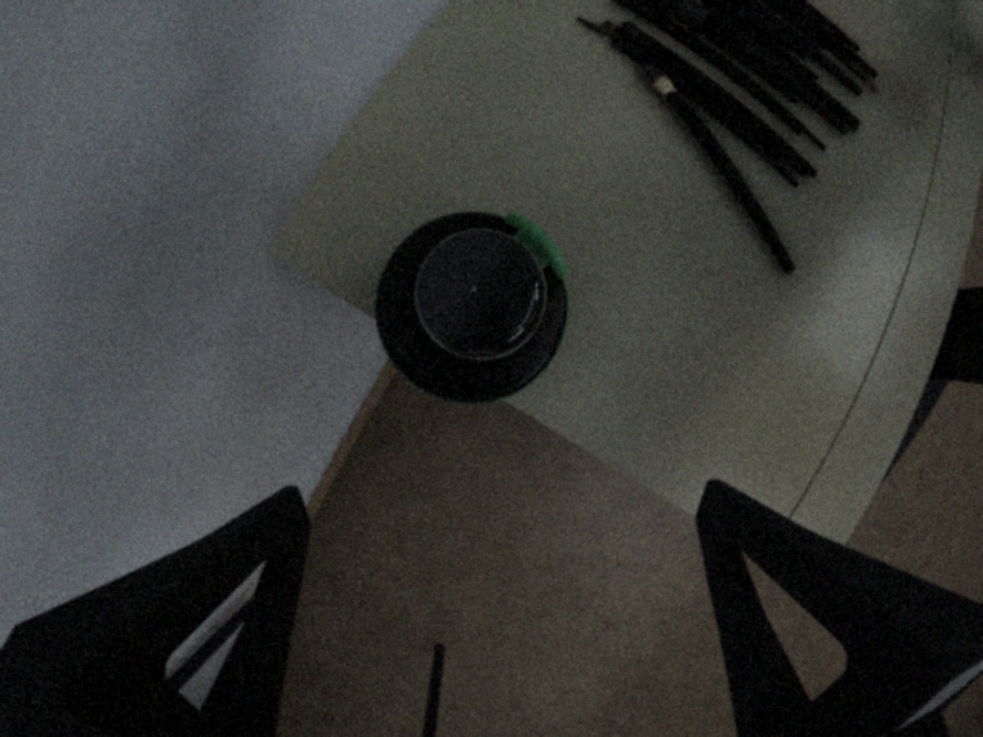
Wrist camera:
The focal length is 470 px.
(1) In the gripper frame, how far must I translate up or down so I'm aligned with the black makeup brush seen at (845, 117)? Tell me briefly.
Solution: Estimate: 0.133 m up.
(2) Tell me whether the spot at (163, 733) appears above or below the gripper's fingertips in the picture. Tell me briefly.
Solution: In the picture, the spot at (163, 733) is below the gripper's fingertips.
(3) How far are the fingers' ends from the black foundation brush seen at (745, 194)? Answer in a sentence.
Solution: The fingertips are 0.287 m from the black foundation brush seen at (745, 194).
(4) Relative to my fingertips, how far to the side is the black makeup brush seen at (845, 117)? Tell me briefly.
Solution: Probably 0.289 m right.
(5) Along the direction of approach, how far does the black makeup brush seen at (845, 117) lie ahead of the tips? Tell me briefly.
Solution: About 0.263 m.
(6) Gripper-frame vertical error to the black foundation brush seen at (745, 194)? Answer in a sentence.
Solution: For the arm to point straight at the black foundation brush seen at (745, 194), its up/down shift in the tool frame is 0.054 m up.
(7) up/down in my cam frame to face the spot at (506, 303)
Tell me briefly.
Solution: Up, in the image.
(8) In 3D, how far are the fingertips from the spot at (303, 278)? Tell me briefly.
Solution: About 0.336 m straight-line.
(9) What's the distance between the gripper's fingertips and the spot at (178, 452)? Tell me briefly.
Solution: About 0.330 m.
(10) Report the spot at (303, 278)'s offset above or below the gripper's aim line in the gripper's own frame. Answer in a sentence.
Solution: In the tool frame, the vertical correction needed to align with the spot at (303, 278) is 0.032 m down.
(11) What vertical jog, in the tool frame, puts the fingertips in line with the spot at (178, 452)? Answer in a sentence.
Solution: The up/down move of the end effector in its own frame that lines it up with the spot at (178, 452) is 0.129 m down.
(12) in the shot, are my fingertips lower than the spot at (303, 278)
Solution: Yes.
